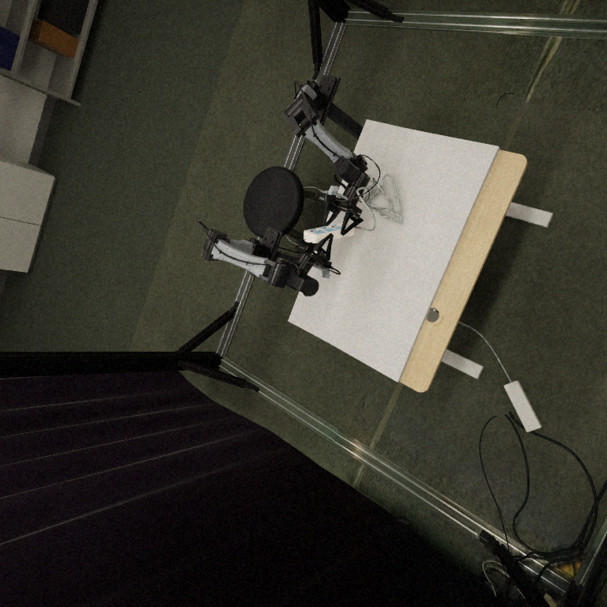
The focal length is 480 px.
Prompt: Which sits closer to the camera, the point at (x=283, y=250) or the power strip @ (x=311, y=234), in this frame?
Response: power strip @ (x=311, y=234)

Prompt: Which sits closer to the camera, the point at (x=503, y=544) or the point at (x=297, y=587), in this frame?
Response: point at (x=297, y=587)

Prompt: Which sits closer to the camera, the point at (x=450, y=538) or the point at (x=370, y=56), in this frame?
Response: point at (x=450, y=538)

Prompt: Depth estimate for the point at (x=229, y=543), please. In m, please. Number only.
Response: 1.71

